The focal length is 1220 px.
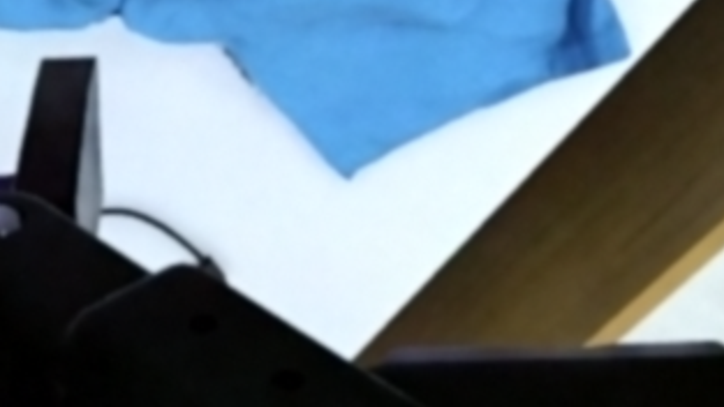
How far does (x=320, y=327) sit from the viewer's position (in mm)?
791

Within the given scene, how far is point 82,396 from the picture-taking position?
0.324ft

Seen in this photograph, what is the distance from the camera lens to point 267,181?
0.69 m

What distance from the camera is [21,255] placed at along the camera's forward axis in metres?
0.11

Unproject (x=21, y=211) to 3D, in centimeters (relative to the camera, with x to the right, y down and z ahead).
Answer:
(-3.2, 0.1, 11.3)

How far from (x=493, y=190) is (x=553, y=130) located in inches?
2.10

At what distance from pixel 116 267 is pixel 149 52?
525 millimetres

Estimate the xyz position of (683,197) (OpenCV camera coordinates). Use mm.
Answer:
(182, -4, 713)

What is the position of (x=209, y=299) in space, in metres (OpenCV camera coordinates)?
(-0.012, 0.008, 0.096)

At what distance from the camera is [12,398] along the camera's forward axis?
0.383 feet

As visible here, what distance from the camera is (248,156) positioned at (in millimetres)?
678

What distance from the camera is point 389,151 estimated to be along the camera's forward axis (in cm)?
68.4

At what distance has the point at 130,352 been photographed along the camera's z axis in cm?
9.1

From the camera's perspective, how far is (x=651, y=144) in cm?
75.0
